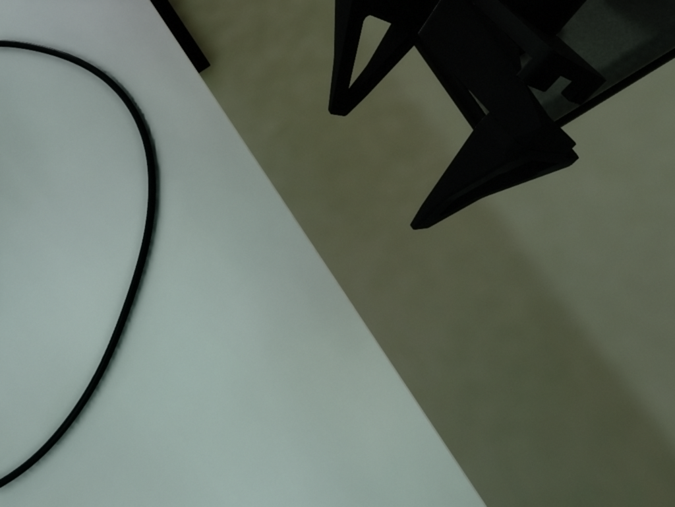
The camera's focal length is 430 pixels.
Query: How far away does the black cable seen at 30,461 sit from the point where this was shot?
[a] 0.301 m
[b] 0.679 m
[c] 0.452 m
Result: [a]
Query: distance from camera to the surface at 38,261?
[a] 0.326 m
[b] 0.151 m
Result: [a]
Query: Based on this photo, what's the distance between the black cable seen at 30,461 and the surface at 38,261?
[a] 0.057 m
[b] 0.144 m
[c] 0.036 m
[d] 0.090 m
Result: [b]
Query: Not the pixel distance, the real one: how far is the surface at 364,457 from the surface at 18,232?
[a] 0.311 m
[b] 1.168 m
[c] 2.264 m
[d] 0.603 m
Result: [a]
Query: Depth check: which is nearer the camera, the surface at 503,164 or the surface at 201,349?
[a] the surface at 503,164
[b] the surface at 201,349
Result: [a]
Query: Estimate how far from the lens the surface at 18,232 is.
[a] 0.330 m
[b] 0.545 m
[c] 0.901 m
[d] 0.200 m
Result: [a]
Query: How far apart are the surface at 201,349 and the surface at 309,451 in real space, point to point?
[a] 0.027 m
[b] 0.042 m
[c] 0.067 m
[d] 0.105 m
Result: [d]
Query: How far away does the surface at 309,451 sit from the point where this was shot?
[a] 0.432 m
[b] 0.292 m
Result: [b]
